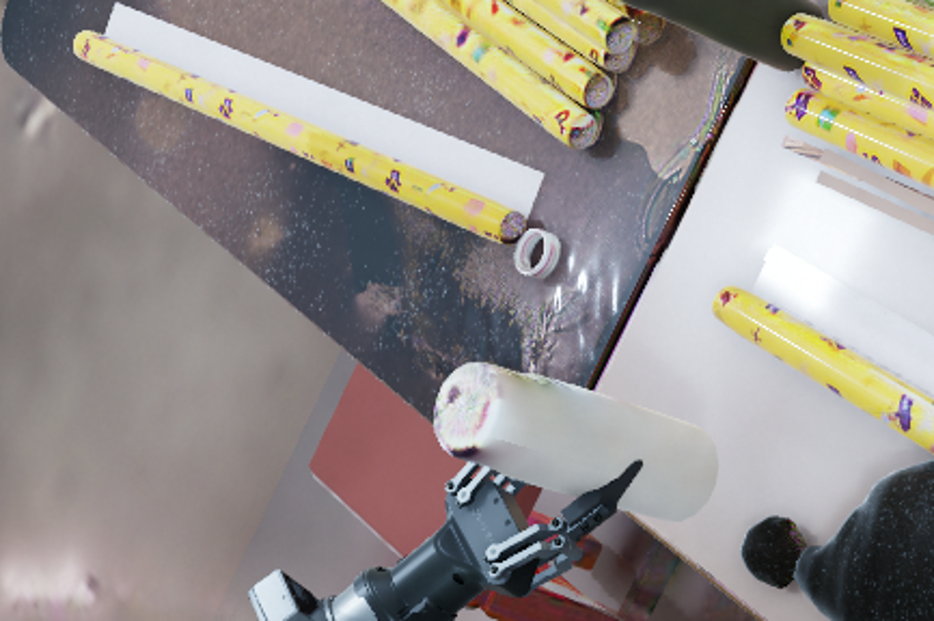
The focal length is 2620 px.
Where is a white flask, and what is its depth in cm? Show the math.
Position in the image: (551, 417)
Edges: (560, 491), (592, 390)
Apparent size = sqrt((592 - 560)^2 + (491 - 390)^2) = 106 px
Physical size: about 6.7 cm
Distance = focal length * physical size / apparent size = 2620 * 6.7 / 106 = 165.6 cm
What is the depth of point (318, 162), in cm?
220.3
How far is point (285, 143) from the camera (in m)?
2.231
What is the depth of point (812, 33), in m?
1.776
